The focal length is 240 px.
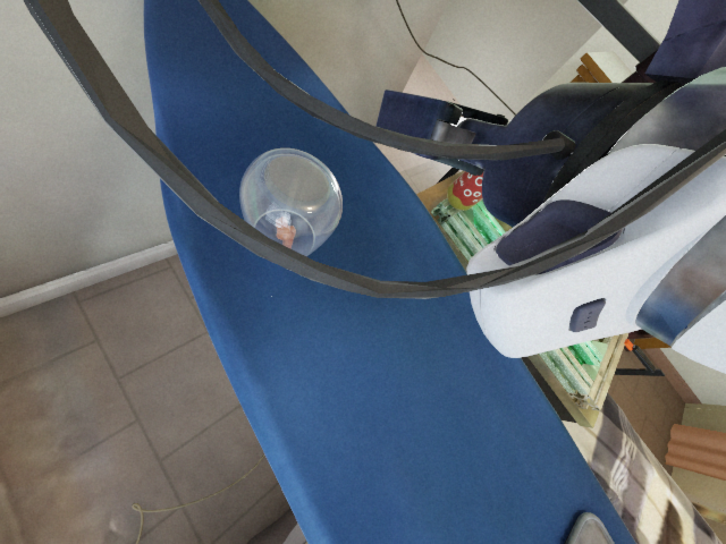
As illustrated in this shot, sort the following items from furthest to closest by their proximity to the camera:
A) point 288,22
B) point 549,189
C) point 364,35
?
point 364,35 → point 288,22 → point 549,189

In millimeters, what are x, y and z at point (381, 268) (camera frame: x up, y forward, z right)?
(5, 325, 25)

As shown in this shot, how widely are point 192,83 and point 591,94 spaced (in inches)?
15.98

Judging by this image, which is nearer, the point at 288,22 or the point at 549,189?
the point at 549,189

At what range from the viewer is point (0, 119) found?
1.411ft

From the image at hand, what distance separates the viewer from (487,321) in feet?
0.315

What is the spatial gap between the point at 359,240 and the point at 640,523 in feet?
2.893

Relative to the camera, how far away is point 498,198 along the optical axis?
0.443 ft

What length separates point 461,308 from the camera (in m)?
0.357

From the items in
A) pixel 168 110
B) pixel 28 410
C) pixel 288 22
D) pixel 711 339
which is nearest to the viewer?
pixel 711 339

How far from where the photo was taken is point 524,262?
6.1cm

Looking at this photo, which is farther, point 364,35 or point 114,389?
point 114,389

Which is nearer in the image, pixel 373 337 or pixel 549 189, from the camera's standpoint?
pixel 549 189

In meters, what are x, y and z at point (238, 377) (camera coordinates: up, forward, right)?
(-0.098, 0.225, -0.114)

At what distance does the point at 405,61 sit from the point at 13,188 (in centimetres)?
110.6

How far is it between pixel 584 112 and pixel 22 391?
1.411m

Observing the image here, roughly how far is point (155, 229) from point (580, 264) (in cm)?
114.4

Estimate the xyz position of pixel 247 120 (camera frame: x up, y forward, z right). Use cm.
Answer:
(19.8, 32.0, -15.1)

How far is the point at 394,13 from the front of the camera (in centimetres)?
67.0

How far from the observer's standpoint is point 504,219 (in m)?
0.144

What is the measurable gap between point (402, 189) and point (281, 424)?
0.349m

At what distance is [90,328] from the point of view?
34.40 inches

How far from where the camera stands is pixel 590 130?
0.312 feet
